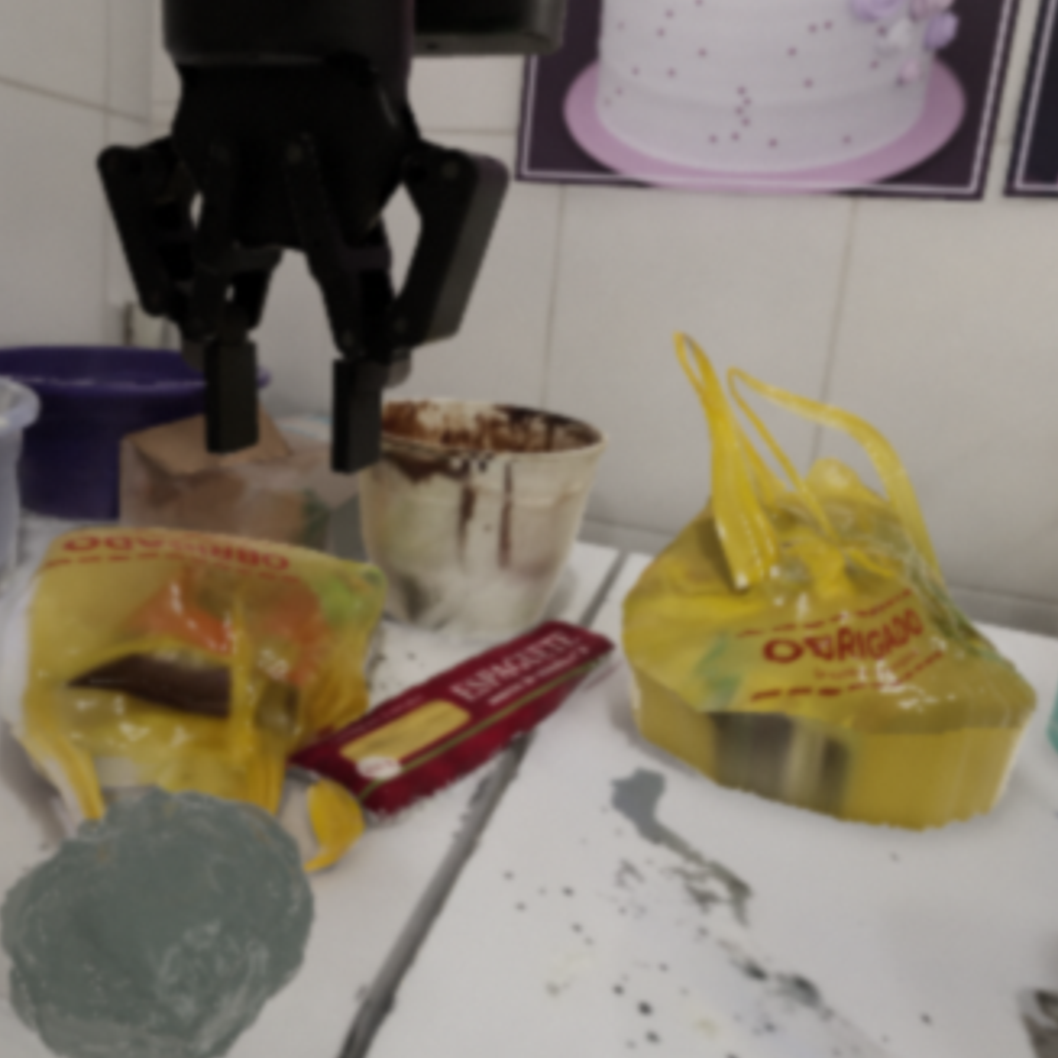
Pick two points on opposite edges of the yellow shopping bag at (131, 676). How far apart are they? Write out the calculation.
True size ~ 20.1 cm
Opposite edges: (3, 665), (368, 698)
Apparent size = sqrt((368 - 3)**2 + (698 - 665)**2) = 366 px
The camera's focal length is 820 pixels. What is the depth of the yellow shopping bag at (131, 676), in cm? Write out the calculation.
Distance from the camera = focal length * true size / apparent size = 820 * 20.1 / 366 = 45.0 cm
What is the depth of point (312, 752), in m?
0.449
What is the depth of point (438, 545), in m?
0.601
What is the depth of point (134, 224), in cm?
27.3
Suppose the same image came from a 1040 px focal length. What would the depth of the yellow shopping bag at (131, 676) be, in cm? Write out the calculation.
Distance from the camera = focal length * true size / apparent size = 1040 * 20.1 / 366 = 57.1 cm
